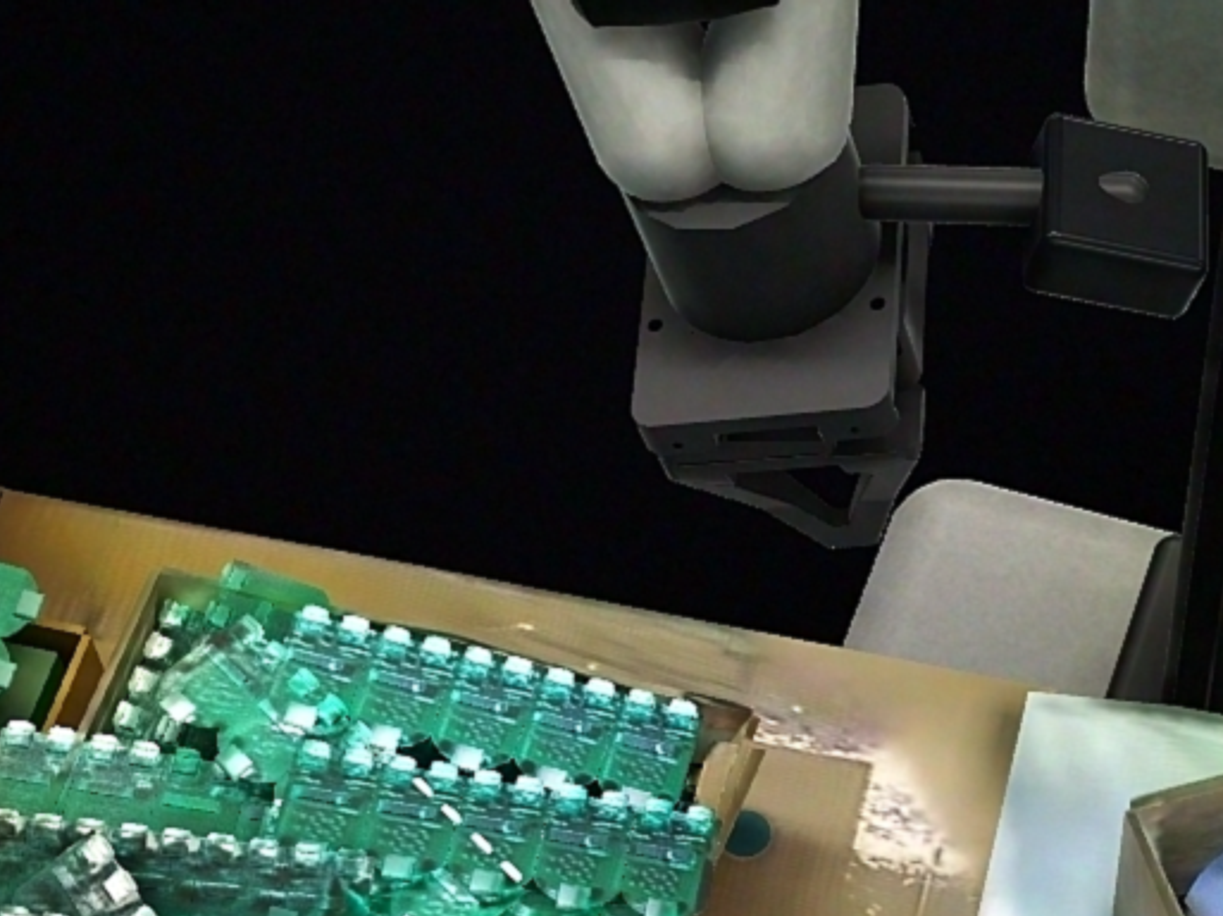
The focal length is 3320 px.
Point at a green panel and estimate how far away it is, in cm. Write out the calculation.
Position in the image: (411, 848)
Edge pixels: (281, 797), (712, 871)
Size in the image = √((712 − 281)² + (871 − 797)²) = 437 px
True size ≈ 13.5 cm
Depth = focal length × true size / size in the image = 3320 × 13.5 / 437 = 102.6 cm
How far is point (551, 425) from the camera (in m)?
2.114
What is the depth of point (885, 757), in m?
1.120
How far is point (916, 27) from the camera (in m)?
2.280
